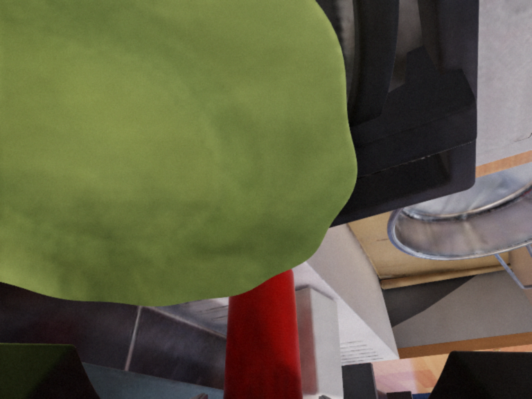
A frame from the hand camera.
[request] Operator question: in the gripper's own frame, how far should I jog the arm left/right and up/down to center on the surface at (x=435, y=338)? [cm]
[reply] 19.5 cm to the right / 13.4 cm down.
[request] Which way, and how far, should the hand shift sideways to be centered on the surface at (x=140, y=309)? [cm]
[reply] 8.0 cm to the left.
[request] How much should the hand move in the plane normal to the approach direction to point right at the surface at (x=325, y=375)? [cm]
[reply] 3.3 cm to the right / 1.1 cm down.
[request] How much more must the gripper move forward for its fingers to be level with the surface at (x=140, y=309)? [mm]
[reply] About 64 mm.
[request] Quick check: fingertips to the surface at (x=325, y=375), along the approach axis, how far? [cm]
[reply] About 2.5 cm.
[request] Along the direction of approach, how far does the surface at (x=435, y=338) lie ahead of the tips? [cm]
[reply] About 19.3 cm.
